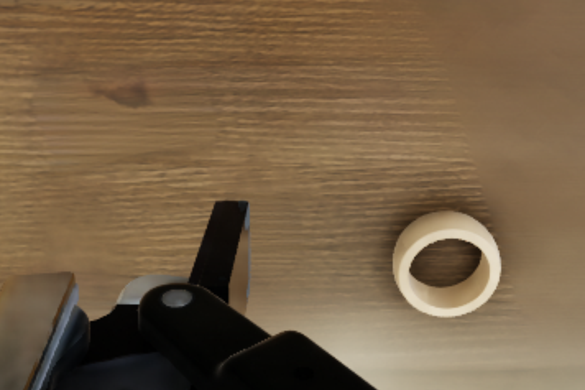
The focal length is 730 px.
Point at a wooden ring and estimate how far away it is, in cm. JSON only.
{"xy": [416, 239], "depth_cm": 28.4}
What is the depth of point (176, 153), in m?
0.287
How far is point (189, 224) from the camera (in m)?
0.299
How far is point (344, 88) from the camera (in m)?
0.277
